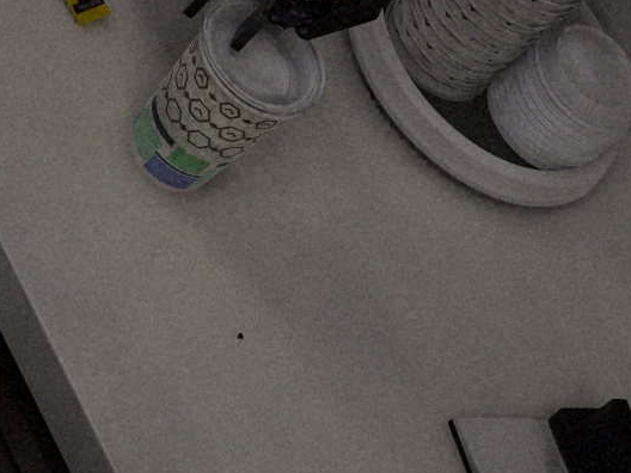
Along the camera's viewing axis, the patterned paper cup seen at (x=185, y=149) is 2.65 meters out.
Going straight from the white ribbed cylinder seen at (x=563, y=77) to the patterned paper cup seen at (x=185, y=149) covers 0.32 meters.
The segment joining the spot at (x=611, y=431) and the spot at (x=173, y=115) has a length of 0.36 meters.
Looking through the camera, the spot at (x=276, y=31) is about 2.61 meters away.
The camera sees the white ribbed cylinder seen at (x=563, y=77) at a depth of 2.84 meters.
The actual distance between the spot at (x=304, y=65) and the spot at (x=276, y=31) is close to 0.06 meters.
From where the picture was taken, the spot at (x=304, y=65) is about 2.66 meters away.
